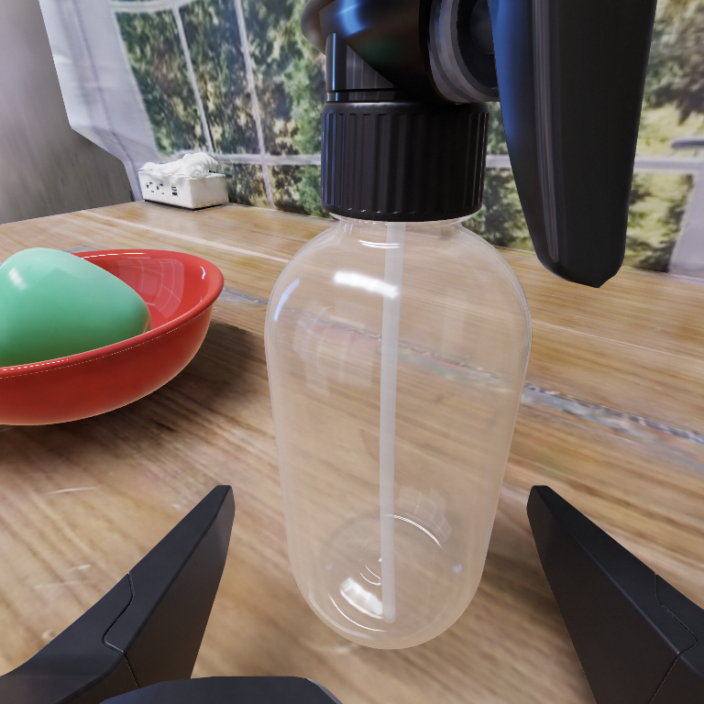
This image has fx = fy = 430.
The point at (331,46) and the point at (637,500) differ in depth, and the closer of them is the point at (331,46).
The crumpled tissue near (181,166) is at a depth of 26.3 inches.
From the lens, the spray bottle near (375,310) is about 3.0 inches away.
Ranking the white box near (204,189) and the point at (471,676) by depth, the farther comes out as the white box near (204,189).
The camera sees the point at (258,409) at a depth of 9.1 inches.
